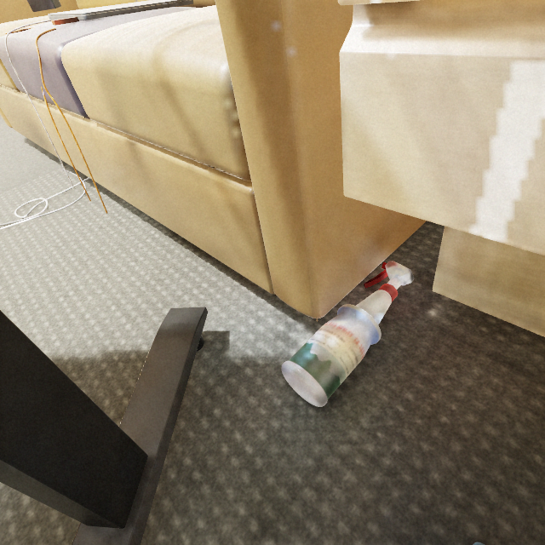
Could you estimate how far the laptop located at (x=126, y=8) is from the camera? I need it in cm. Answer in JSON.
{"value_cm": 93.5}
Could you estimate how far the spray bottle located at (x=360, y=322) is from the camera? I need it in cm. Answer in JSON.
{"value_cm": 57.5}
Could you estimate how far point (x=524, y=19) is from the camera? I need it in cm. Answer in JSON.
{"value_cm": 15.6}
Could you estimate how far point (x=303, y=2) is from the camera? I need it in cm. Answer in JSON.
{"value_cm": 31.4}
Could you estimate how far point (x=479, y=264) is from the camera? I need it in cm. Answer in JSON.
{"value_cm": 49.7}
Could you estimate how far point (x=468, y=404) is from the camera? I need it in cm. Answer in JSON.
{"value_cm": 52.5}
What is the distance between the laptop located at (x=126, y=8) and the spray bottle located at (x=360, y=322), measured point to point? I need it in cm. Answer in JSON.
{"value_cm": 99.0}
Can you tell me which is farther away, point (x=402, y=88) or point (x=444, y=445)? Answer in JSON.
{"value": "point (x=444, y=445)"}
